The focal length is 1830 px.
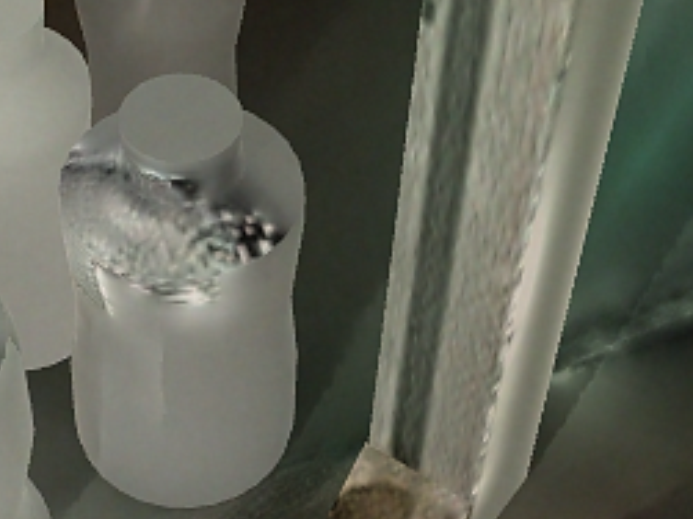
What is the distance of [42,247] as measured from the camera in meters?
0.439

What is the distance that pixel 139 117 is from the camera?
0.382 metres

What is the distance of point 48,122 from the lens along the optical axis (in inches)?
16.15

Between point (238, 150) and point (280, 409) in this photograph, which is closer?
point (238, 150)

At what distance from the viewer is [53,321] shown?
0.460m

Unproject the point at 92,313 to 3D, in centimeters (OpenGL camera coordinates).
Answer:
(-5.7, -1.2, -40.5)

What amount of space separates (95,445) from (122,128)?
0.324ft

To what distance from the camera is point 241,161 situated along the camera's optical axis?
0.389 meters

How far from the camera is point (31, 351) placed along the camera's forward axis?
464 mm

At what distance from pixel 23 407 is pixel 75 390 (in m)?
0.053

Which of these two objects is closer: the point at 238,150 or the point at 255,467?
the point at 238,150

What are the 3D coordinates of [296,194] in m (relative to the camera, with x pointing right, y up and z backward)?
(-0.011, 0.014, -0.398)

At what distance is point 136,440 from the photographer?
429 mm

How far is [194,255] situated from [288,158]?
1.39 inches

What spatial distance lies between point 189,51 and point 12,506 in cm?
12.5

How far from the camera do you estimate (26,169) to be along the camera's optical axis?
413 millimetres
